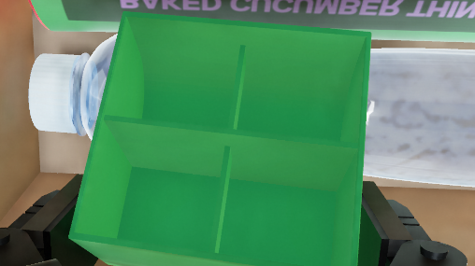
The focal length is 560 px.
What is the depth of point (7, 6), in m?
0.232
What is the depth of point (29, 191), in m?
0.272
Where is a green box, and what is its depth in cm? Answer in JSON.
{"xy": [179, 160], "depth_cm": 15.6}
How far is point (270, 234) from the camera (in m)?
0.157
